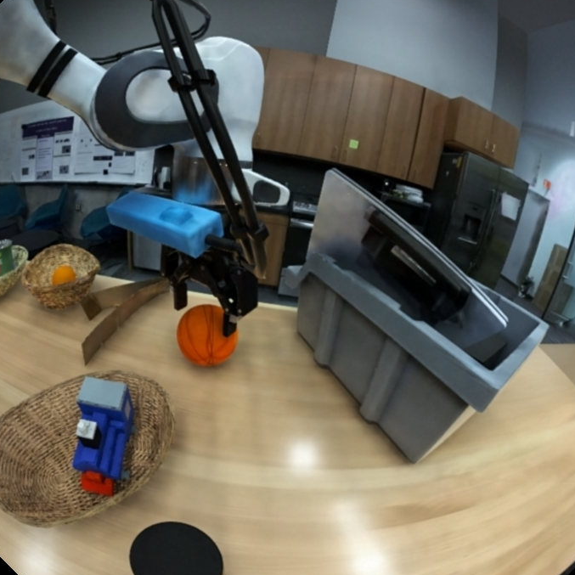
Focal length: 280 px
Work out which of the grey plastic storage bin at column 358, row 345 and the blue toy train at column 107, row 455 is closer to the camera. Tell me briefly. The closer one is the blue toy train.
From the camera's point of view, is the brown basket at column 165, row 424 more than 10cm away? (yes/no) Yes.
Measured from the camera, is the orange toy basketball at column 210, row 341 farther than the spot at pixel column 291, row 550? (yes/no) Yes.
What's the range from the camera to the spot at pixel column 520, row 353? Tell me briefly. Roughly 21.3cm.
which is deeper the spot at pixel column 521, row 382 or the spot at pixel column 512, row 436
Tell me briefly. the spot at pixel column 521, row 382
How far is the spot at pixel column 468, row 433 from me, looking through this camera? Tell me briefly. Around 31.0cm.
